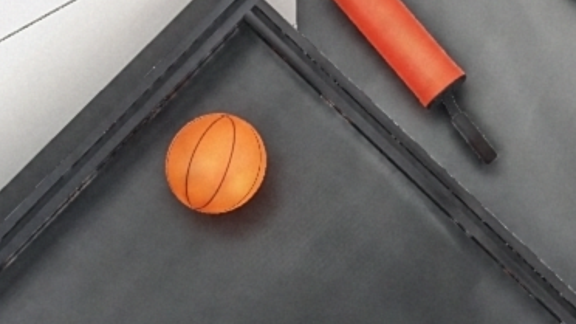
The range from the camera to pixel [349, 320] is 150 cm.
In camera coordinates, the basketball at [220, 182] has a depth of 145 cm.
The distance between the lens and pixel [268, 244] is 151 cm.
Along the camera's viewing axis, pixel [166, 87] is 151 cm out.
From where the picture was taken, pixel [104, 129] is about 151 cm away.
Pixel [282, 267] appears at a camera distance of 151 cm.
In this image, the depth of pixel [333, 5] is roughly 153 cm.
